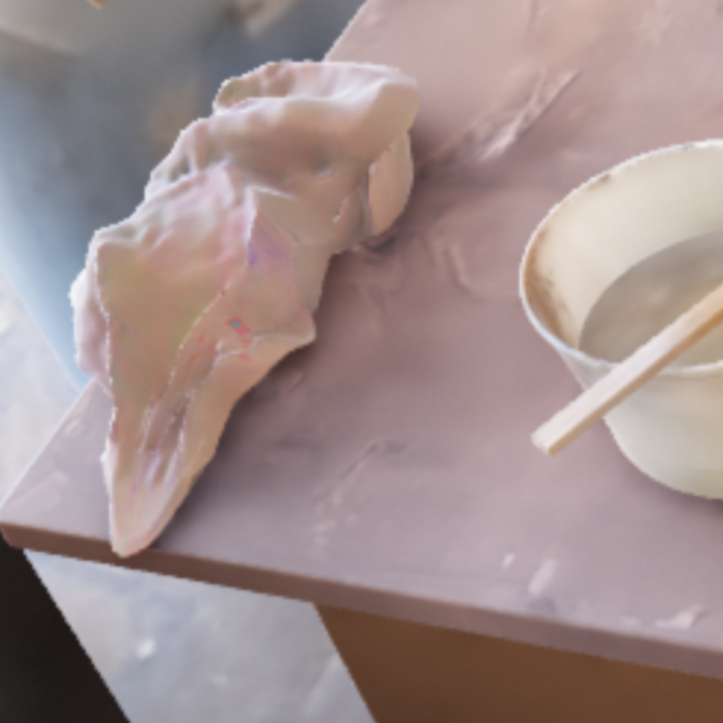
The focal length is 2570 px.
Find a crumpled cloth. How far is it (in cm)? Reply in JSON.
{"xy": [190, 352], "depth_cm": 101.5}
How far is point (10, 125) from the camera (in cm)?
144.1
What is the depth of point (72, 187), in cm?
146.9
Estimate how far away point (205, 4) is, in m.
1.42
